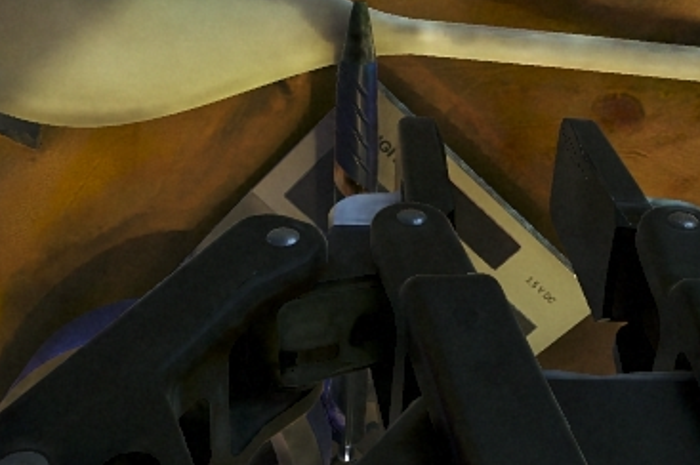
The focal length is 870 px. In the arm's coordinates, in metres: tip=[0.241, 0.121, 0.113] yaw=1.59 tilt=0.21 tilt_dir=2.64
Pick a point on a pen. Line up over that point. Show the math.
Pen: at (351, 140)
Where the gripper would land: (404, 88)
Offset right in the picture ≈ -0.021 m
Offset up in the picture ≈ -0.007 m
Picture right, in the arm's axes = (cos(yaw), sin(yaw)) = (cos(1.59), sin(1.59)) = (-0.019, 1.000)
Picture up, in the arm's axes = (-sin(yaw), cos(yaw)) = (-1.000, -0.019)
Move = offset right · picture right + offset up · picture up = -0.021 · (-0.019, 1.000) + (-0.007) · (-1.000, -0.019) = (0.007, -0.021) m
New position = tip + move = (0.241, 0.121) + (0.007, -0.021) = (0.248, 0.100) m
Distance to move = √(0.007² + (-0.021)²) = 0.022 m
Lined up to begin with (within 0.02 m)? 0.022 ≥ 0.02, so no
